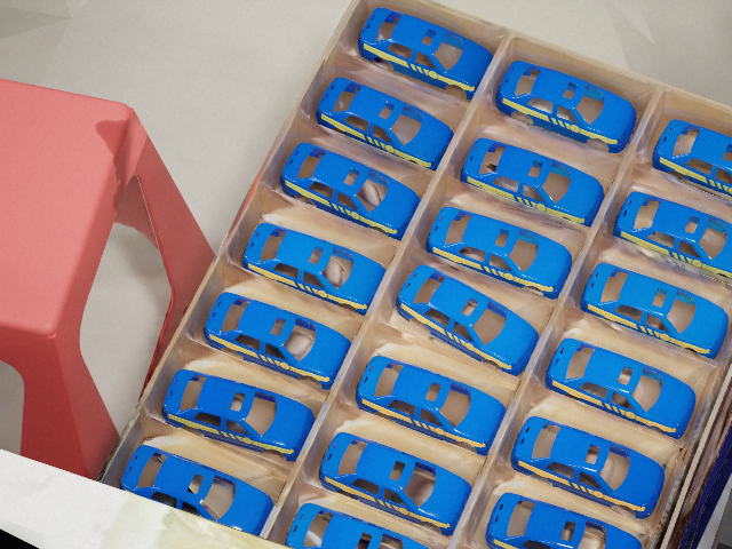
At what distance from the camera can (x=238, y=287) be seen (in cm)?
197.8

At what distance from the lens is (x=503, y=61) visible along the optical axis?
205.8 centimetres

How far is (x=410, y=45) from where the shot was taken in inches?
80.92

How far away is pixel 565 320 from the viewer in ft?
6.405

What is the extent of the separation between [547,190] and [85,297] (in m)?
0.446

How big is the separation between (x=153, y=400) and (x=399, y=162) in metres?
0.323

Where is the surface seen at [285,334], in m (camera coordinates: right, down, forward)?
(-0.071, 0.053, 1.917)

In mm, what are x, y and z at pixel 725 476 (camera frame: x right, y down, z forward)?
(397, 223, 2403)

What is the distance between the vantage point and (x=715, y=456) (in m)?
2.008

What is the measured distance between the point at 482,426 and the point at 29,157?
0.516 metres

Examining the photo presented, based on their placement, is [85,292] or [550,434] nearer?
[550,434]

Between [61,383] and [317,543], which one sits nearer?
[317,543]

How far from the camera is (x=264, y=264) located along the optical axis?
1961 millimetres

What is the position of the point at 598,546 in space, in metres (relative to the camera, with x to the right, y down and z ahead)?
(0.199, 0.232, 1.863)

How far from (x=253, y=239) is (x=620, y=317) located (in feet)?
1.108

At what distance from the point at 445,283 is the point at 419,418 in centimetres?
12.9

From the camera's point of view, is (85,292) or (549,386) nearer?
(549,386)

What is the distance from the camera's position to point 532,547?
186.3cm

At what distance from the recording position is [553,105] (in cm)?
206.7

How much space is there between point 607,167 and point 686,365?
0.212 metres

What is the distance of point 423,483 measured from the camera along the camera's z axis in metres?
1.893
